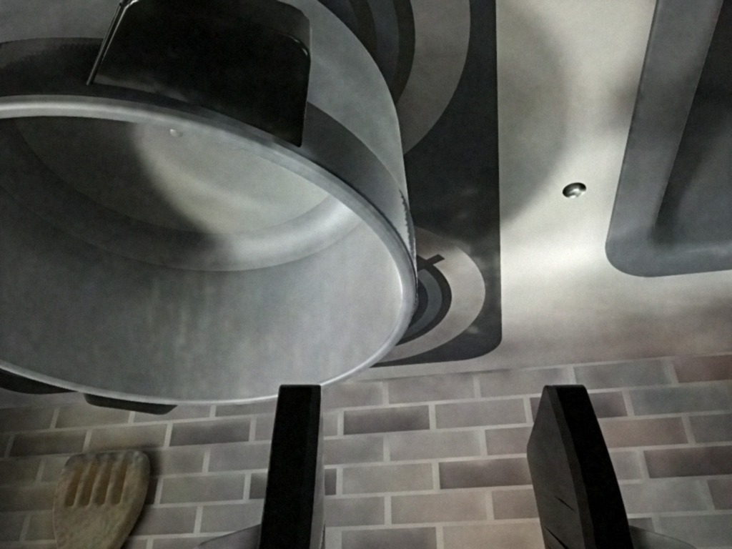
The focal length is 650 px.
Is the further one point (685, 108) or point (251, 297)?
point (251, 297)

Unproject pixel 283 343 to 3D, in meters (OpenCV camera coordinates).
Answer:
(-0.026, 0.022, 0.205)

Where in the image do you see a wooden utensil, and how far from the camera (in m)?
(94,484), 0.318 m

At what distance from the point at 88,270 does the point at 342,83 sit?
0.118 m

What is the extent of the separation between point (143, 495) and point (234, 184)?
0.189 meters

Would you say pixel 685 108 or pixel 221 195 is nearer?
pixel 685 108

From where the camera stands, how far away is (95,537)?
0.303m

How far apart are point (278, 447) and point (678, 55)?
13.8cm

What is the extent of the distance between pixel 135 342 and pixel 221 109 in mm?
121

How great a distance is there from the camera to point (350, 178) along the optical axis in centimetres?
12.0

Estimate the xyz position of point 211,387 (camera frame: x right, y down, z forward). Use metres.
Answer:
(-0.049, 0.035, 0.204)

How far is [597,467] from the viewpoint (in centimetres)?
9.9

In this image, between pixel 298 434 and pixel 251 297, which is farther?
pixel 251 297

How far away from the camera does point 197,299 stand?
8.63 inches

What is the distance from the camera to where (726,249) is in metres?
0.233

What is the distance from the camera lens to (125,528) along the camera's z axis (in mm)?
305

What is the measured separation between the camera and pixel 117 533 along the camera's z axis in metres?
0.302

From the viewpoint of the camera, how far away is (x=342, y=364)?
18.7 cm
